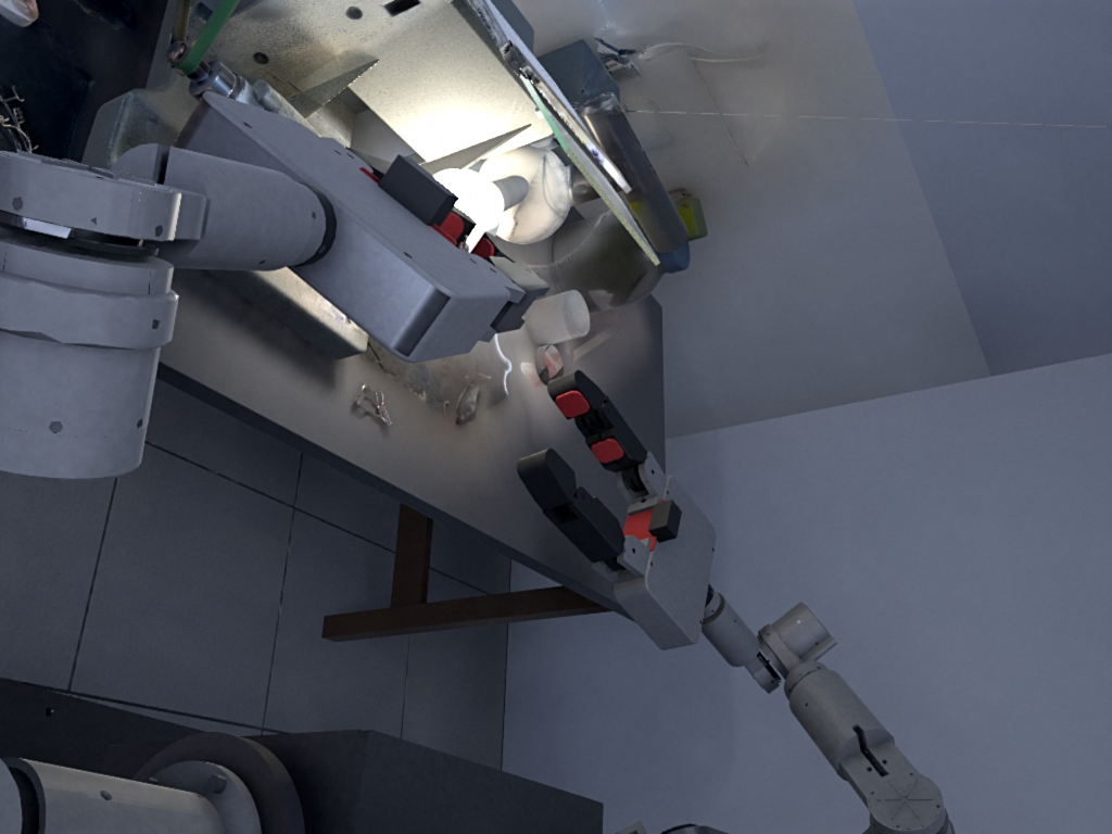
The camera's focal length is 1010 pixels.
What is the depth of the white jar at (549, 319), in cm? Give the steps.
Real size ≈ 9.4 cm
Edges: (527, 325), (588, 310)
Size in pixels = √((588 − 527)² + (325 − 310)²) = 63 px
Distance = focal length × real size ÷ size in pixels = 1010 × 9.4 ÷ 63 = 150.7 cm
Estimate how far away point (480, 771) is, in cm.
71.0
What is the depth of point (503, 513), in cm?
130.5
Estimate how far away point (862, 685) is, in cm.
209.6
